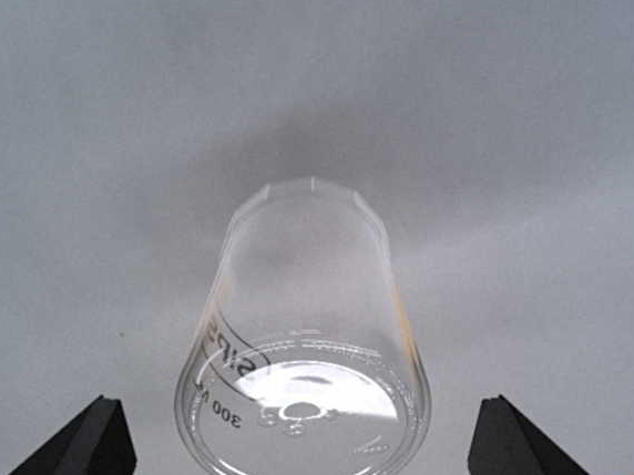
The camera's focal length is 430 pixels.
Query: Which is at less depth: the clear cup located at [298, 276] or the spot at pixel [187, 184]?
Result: The clear cup located at [298, 276].
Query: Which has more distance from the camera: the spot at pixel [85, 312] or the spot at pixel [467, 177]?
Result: The spot at pixel [85, 312].
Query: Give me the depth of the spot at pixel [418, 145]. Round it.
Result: 18 centimetres.
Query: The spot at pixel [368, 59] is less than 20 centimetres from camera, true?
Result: Yes.
